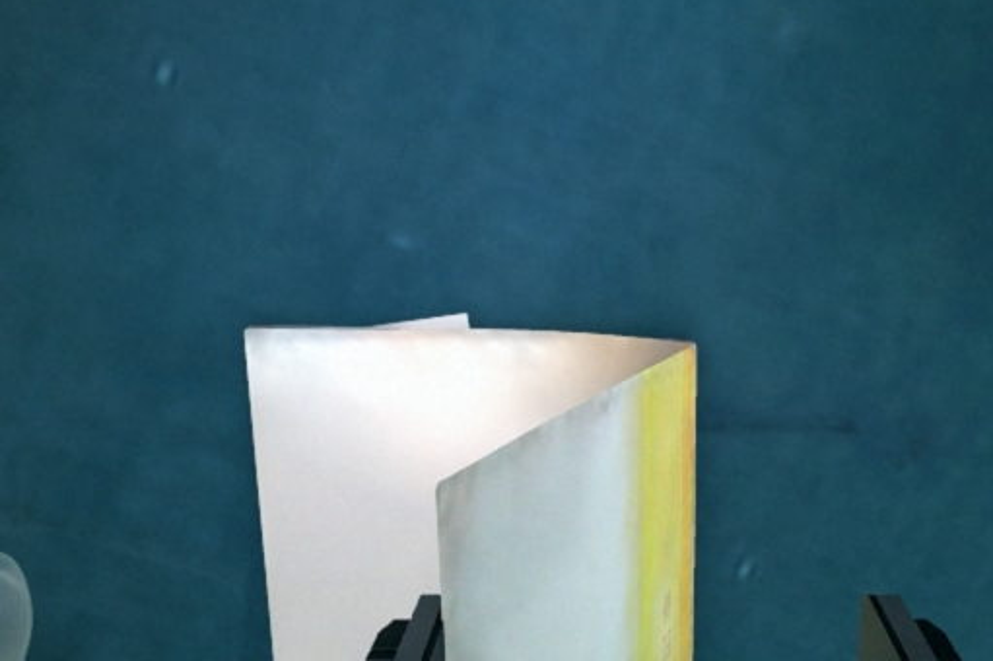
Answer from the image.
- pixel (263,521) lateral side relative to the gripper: left
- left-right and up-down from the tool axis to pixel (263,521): left 12.9 cm, then down 2.7 cm
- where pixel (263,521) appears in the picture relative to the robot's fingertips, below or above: above
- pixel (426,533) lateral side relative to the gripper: left
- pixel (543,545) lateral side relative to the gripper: left
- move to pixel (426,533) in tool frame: left 7.5 cm, then down 3.3 cm, then forward 11.0 cm
